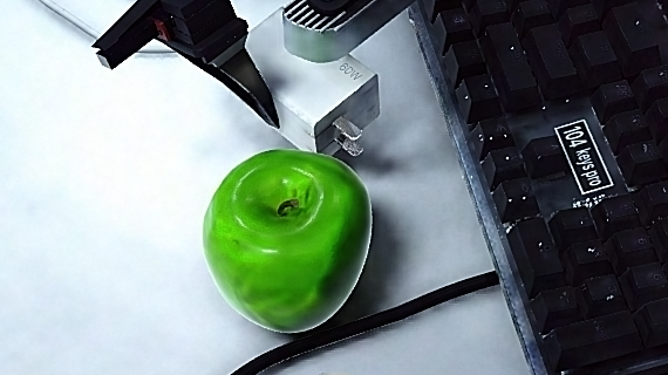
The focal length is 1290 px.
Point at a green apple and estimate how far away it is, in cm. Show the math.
Position in the image: (312, 225)
Endpoints: (256, 323), (313, 152)
Size in pixels = √((313 - 256)² + (323 - 152)²) = 180 px
Actual size ≈ 8.1 cm
Depth = focal length · actual size / size in pixels = 1290 · 8.1 / 180 = 58.0 cm
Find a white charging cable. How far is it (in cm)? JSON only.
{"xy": [87, 27], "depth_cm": 73.0}
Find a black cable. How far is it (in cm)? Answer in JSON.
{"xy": [401, 312], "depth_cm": 59.6}
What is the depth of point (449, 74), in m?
0.634
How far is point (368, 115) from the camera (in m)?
0.631
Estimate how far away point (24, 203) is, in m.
0.678
